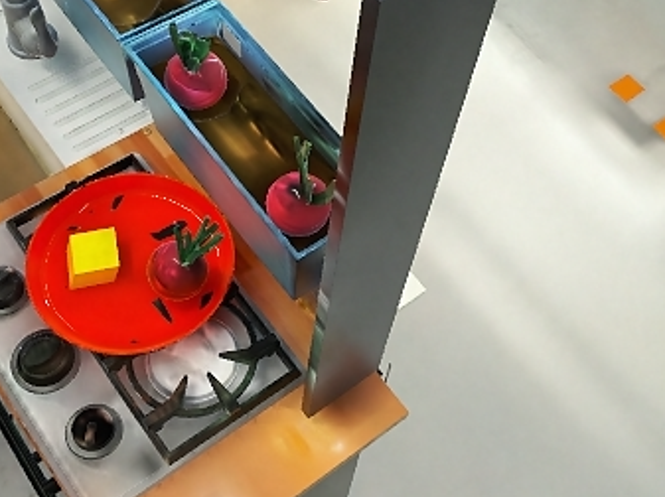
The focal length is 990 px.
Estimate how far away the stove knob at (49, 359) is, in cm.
83.6
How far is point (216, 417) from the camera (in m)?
0.865
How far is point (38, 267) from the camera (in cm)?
89.0
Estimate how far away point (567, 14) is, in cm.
195.7
